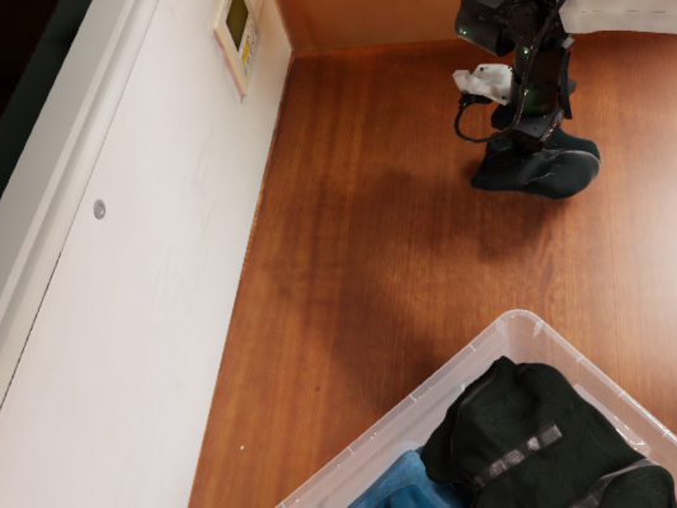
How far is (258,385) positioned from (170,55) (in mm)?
408

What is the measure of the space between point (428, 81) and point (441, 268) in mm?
347

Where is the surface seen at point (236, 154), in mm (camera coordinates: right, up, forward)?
(-139, 137, 998)

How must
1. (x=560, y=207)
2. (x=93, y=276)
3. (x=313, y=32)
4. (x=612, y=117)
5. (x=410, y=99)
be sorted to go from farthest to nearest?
(x=313, y=32) > (x=410, y=99) > (x=612, y=117) > (x=560, y=207) > (x=93, y=276)

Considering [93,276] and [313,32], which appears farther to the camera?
[313,32]

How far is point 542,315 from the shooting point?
0.881 m

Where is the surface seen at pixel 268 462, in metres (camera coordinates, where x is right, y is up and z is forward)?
(-0.082, -0.245, 0.851)

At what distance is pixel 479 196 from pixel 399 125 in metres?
0.186

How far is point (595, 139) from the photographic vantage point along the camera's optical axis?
1011 millimetres

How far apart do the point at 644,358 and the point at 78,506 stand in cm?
61.8

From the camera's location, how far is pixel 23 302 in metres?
0.568

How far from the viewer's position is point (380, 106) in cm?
113.0

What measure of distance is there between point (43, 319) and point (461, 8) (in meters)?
0.547

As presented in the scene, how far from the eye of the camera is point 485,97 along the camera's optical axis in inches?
35.15

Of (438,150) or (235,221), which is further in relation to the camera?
(438,150)

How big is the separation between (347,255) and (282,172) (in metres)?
0.192

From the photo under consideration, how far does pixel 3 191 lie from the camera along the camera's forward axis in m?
0.621

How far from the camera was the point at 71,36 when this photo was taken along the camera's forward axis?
718 millimetres

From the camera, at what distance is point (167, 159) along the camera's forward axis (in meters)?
0.799

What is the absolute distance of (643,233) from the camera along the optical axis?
91.5cm

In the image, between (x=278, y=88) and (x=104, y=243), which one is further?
(x=278, y=88)

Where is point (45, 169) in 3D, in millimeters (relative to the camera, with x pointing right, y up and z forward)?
(-252, 73, 627)

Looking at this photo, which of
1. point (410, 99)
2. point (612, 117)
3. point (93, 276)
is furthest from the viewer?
point (410, 99)
